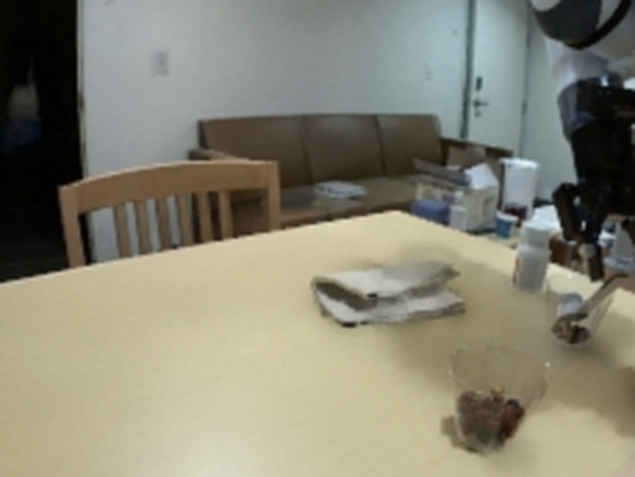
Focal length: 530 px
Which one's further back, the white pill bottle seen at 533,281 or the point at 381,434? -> the white pill bottle seen at 533,281
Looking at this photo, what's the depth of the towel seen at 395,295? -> ~667 mm
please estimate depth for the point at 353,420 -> ~444 mm
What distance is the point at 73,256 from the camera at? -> ~928 mm
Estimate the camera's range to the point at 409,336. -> ~596 mm
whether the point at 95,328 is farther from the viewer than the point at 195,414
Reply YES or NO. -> YES
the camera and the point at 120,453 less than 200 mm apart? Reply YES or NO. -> NO
